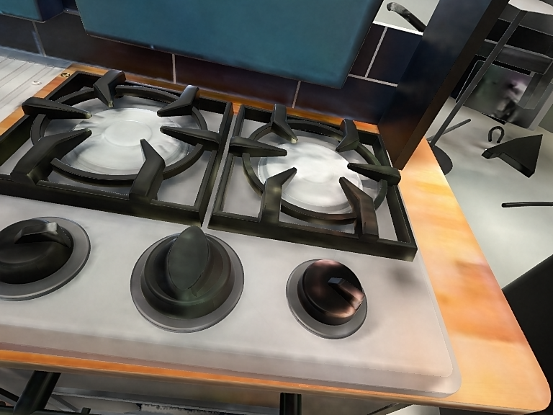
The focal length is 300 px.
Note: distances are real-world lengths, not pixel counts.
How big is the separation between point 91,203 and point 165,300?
0.082 m

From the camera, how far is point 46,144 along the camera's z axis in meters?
0.184

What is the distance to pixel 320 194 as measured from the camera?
0.736 feet

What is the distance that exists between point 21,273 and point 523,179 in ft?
6.006

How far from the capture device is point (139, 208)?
183 millimetres

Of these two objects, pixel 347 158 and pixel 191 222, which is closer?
pixel 191 222

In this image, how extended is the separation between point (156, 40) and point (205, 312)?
0.238 metres

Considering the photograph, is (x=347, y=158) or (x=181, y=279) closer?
(x=181, y=279)

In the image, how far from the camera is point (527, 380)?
0.181 metres

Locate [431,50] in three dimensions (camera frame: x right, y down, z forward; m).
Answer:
(0.135, -0.137, 0.265)

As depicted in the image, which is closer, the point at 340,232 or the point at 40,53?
the point at 340,232

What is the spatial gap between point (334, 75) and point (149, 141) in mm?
174

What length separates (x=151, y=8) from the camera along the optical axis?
24.7 cm

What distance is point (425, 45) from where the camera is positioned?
27.6cm

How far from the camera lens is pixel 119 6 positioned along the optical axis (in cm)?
24.7

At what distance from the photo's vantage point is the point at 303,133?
0.940 ft

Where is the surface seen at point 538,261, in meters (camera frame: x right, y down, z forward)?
(0.924, 0.191, 1.072)

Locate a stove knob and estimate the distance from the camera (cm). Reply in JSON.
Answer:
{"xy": [39, 241], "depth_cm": 14.8}
